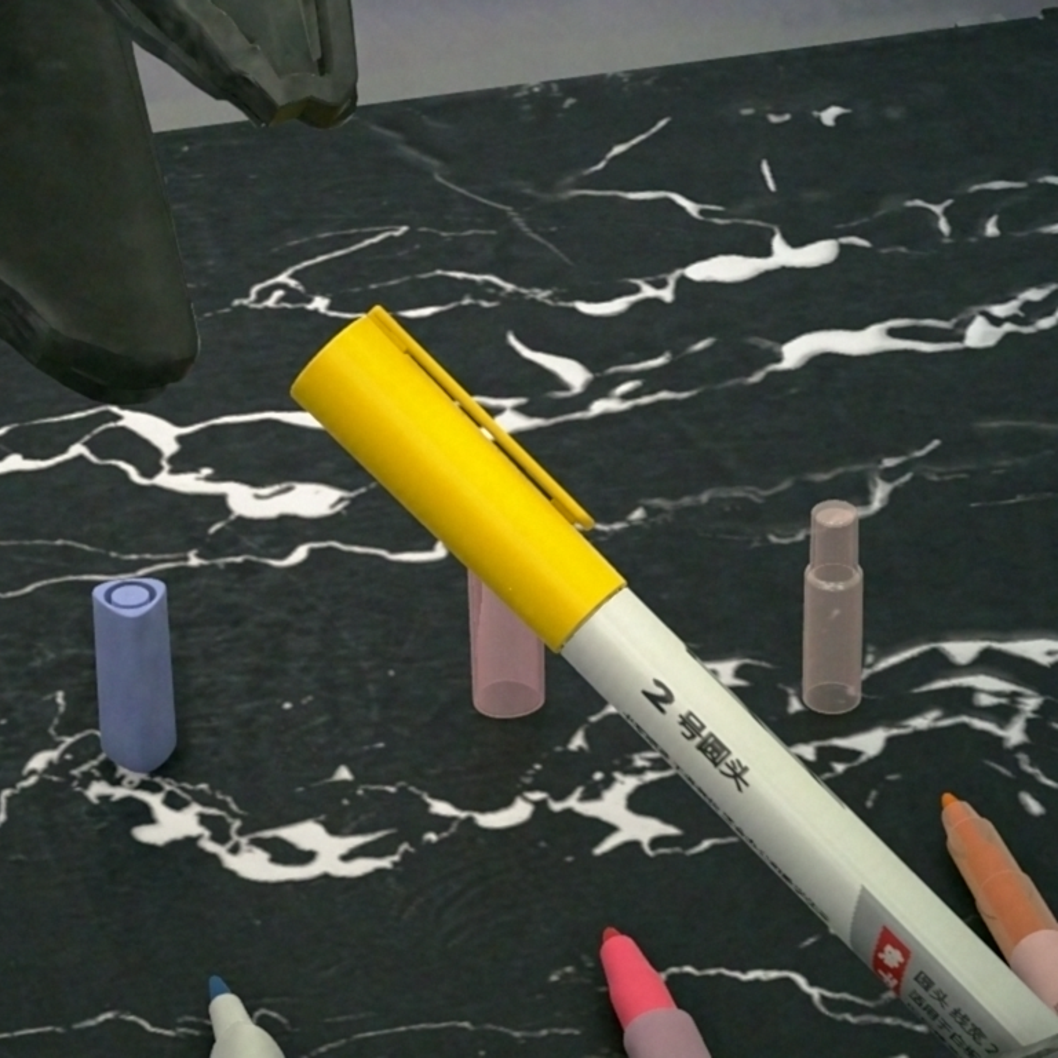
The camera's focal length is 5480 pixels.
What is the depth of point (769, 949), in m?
0.841
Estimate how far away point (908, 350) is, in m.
0.997
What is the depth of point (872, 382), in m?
0.988
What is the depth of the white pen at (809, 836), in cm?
56.5
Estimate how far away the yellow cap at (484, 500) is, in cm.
58.1
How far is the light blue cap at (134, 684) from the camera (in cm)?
90.4
